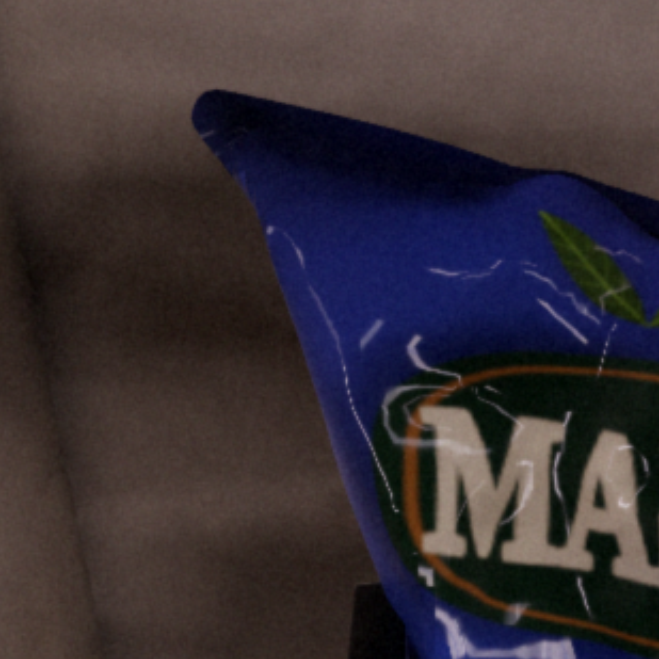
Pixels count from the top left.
| the surface at <579, 24> distance to camera | 23.1 cm |
| camera-to-surface at <472, 448> distance | 13.5 cm |
| camera range to the surface at <587, 613> | 13.2 cm |
